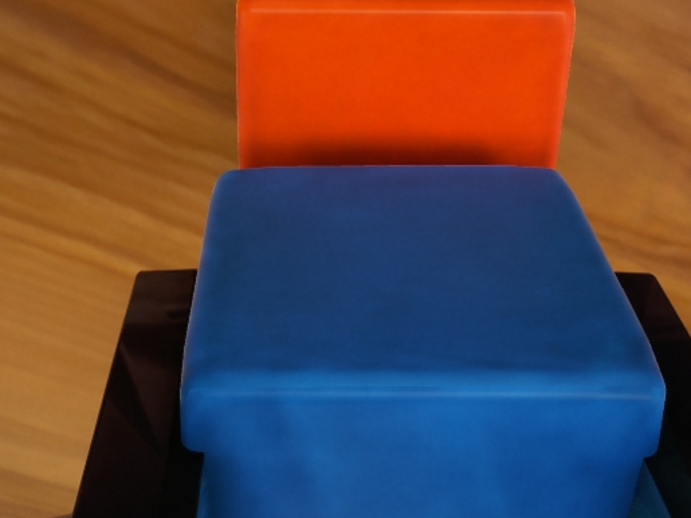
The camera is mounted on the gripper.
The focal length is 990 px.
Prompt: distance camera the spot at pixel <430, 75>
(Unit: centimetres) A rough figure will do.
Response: 9

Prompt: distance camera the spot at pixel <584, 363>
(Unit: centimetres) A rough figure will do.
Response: 6

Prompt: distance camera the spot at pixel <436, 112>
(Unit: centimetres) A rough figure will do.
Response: 9

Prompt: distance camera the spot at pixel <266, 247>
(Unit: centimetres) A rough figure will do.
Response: 7

